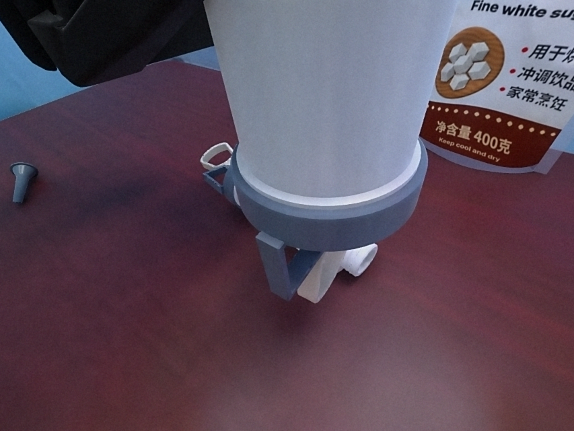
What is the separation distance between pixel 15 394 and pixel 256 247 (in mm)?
165

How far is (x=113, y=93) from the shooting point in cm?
47.2

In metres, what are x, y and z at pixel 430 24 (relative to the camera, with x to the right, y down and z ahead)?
(0.020, -0.027, 0.037)

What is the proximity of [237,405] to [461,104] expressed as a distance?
0.940ft

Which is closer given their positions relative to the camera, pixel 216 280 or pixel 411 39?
pixel 411 39

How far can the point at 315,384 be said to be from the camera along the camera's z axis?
5.83 inches

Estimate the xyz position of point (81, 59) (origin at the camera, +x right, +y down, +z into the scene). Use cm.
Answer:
(-5.0, -3.8, 6.7)

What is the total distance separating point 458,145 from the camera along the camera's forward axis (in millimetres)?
253

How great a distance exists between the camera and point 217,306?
0.18 metres

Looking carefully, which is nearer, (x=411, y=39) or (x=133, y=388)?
(x=411, y=39)

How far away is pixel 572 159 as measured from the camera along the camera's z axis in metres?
0.25

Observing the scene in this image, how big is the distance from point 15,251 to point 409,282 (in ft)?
1.07

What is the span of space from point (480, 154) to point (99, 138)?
45.1cm

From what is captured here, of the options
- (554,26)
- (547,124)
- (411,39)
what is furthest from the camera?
(547,124)

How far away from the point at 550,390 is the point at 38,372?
29.1cm

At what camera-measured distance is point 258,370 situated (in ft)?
0.51

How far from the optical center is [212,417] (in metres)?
0.14

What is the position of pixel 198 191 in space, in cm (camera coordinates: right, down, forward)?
(-8.8, -2.4, 27.2)

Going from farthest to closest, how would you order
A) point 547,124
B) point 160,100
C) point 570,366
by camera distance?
point 160,100 → point 547,124 → point 570,366

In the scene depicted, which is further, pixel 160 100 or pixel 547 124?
pixel 160 100

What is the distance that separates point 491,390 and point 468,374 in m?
0.01

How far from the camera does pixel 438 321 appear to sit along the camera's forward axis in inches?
6.44

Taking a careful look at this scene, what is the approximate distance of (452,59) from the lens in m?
0.23
